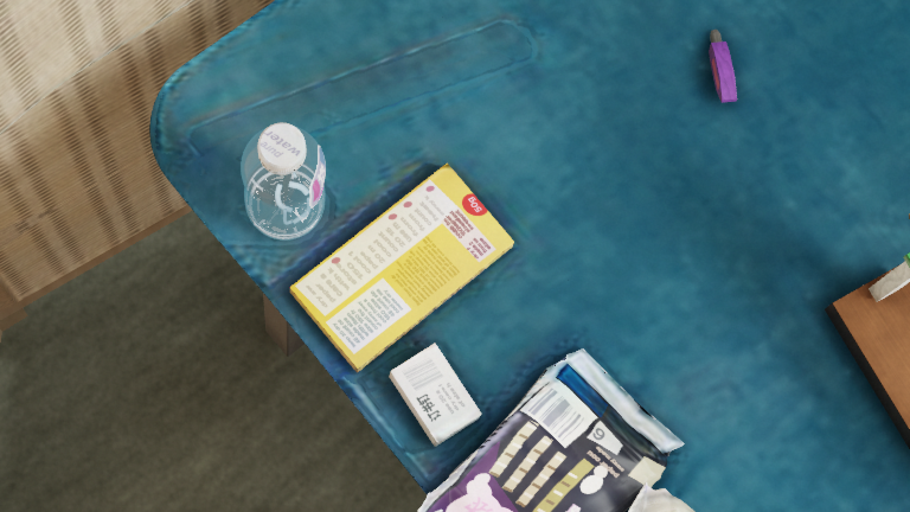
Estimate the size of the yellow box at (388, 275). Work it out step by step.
Real size ≈ 15.4 cm
Edges: (322, 330), (480, 202)
Apparent size = √((480 - 322)² + (330 - 202)²) = 203 px
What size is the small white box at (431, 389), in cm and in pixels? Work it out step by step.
Real size ≈ 6.4 cm
Edges: (411, 358), (458, 431)
Apparent size = √((458 - 411)² + (431 - 358)²) = 87 px
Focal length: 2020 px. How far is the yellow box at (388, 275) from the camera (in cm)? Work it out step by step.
Distance from the camera = focal length × real size / apparent size = 2020 × 15.4 / 203 = 153.2 cm
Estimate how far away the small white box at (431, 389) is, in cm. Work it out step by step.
Distance from the camera = focal length × real size / apparent size = 2020 × 6.4 / 87 = 148.6 cm
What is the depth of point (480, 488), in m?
1.468
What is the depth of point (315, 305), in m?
1.493
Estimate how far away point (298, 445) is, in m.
2.229
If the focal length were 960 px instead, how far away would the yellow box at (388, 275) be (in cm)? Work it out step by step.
Distance from the camera = focal length × real size / apparent size = 960 × 15.4 / 203 = 72.8 cm
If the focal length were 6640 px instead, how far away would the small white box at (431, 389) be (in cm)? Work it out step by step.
Distance from the camera = focal length × real size / apparent size = 6640 × 6.4 / 87 = 488.5 cm
